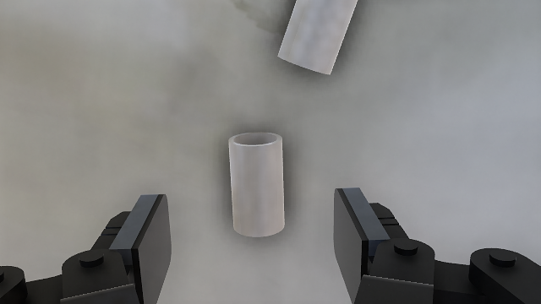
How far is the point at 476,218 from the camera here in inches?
8.26

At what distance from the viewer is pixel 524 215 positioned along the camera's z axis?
0.211 metres

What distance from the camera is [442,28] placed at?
0.187 metres

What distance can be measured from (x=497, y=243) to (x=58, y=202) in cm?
17.6

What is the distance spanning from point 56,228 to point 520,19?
0.191 m

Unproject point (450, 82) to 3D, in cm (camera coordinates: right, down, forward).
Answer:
(6.7, -2.6, 19.3)

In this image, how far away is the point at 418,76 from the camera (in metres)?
0.192

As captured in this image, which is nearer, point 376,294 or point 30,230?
point 376,294

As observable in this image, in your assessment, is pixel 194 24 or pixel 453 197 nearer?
pixel 194 24

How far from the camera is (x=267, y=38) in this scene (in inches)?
7.28

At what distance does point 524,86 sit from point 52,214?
186mm

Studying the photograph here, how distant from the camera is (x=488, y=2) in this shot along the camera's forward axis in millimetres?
185

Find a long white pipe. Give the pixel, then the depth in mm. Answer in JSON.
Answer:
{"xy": [317, 26], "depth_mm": 165}

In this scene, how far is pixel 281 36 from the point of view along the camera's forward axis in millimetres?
185

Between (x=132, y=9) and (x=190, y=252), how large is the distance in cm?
9.5

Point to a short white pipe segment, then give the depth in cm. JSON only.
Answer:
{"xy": [249, 200], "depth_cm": 18.3}

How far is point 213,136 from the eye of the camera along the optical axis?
0.637 ft

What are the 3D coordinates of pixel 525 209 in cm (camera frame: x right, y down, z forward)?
(10.3, 2.3, 21.0)

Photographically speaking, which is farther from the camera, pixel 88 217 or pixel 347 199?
pixel 88 217
